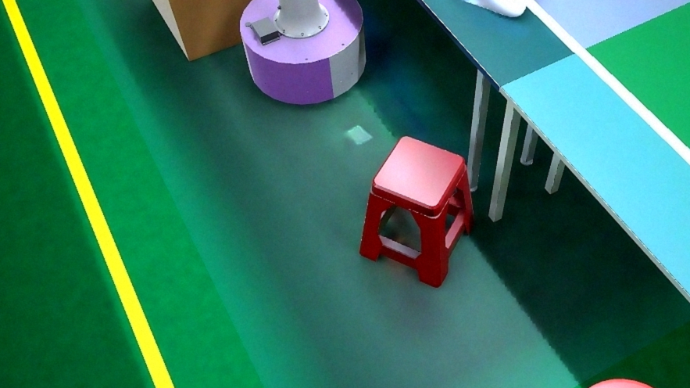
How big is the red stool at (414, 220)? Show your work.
True span ≈ 48.0 cm
Opposite edges: (397, 261), (446, 150)
Span in pixels = √((446 − 397)² + (261 − 150)²) = 121 px
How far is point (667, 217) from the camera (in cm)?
206.7
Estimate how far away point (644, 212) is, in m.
2.079
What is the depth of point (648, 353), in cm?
263.1
